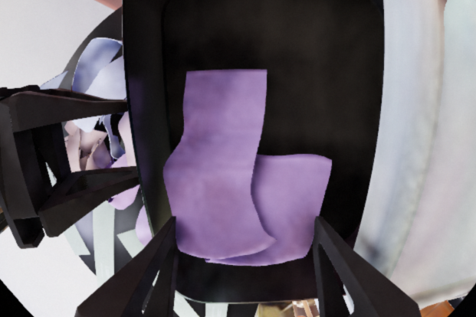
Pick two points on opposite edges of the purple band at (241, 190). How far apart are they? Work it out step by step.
True span ≈ 10.1 cm
Endpoints: (224, 263), (266, 88)
Span in the image = √((266 − 224)² + (263 − 88)²) = 180 px
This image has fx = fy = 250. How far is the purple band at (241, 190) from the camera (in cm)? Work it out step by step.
Distance = focal length × true span / span in the image = 250 × 10.1 / 180 = 14.0 cm
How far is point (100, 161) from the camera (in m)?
0.354
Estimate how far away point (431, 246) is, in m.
0.113
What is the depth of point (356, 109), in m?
0.155
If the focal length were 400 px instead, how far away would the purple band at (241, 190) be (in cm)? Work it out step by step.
Distance = focal length × true span / span in the image = 400 × 10.1 / 180 = 22.4 cm
